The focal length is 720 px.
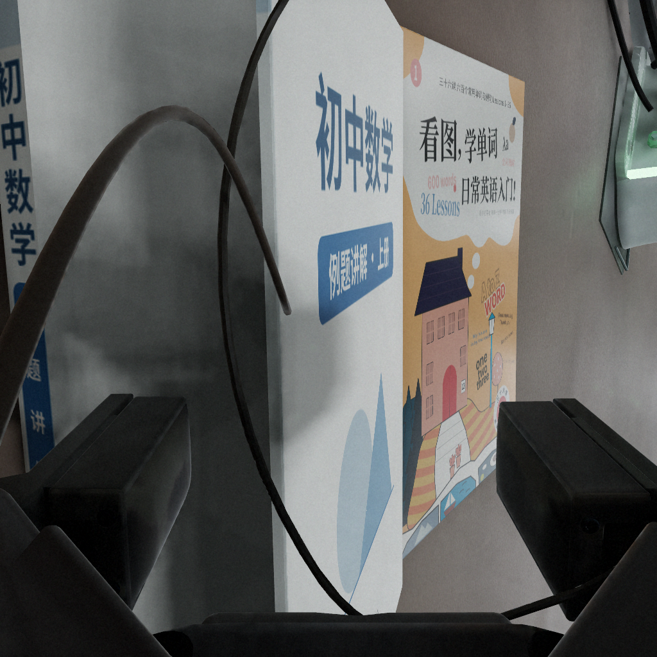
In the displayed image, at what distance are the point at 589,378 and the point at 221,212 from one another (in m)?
0.725

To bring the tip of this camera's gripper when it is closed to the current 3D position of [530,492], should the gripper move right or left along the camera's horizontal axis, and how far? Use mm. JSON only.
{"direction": "right", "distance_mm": 29}

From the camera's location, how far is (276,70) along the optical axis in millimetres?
127

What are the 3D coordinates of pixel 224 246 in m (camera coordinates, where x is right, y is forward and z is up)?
(-0.012, 0.081, 0.009)

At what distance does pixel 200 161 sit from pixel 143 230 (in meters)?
0.028

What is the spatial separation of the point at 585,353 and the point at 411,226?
1.541ft

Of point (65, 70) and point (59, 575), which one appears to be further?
point (65, 70)

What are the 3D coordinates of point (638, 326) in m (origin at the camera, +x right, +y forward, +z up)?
(0.435, 1.011, 0.002)

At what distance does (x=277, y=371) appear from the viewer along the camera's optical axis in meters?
0.135

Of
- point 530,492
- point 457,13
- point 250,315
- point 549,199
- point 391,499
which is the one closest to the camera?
point 530,492

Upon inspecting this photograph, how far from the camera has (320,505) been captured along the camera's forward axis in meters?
0.167

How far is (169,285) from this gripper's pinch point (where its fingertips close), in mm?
63

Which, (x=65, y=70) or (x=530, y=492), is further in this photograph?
(x=65, y=70)

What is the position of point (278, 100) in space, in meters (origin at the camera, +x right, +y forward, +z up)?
(-0.009, 0.128, 0.041)

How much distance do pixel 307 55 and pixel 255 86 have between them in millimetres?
68

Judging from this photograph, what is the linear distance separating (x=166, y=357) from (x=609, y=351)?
74.1 centimetres

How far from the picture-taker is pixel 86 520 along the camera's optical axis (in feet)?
0.328

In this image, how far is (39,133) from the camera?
0.150 m

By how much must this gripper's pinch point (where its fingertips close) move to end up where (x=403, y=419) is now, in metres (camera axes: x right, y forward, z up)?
(0.030, 0.160, -0.018)

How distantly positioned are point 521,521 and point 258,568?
131 mm

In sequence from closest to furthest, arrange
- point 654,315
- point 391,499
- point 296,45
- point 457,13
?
point 296,45 → point 391,499 → point 457,13 → point 654,315

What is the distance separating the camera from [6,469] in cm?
16.7

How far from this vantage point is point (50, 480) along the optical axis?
0.102 metres

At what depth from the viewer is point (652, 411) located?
1.230 meters

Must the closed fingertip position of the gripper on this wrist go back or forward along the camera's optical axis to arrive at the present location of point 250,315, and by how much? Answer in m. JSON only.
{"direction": "forward", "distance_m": 0.061}

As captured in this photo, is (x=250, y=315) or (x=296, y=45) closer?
(x=296, y=45)

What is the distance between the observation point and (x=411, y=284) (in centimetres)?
31.2
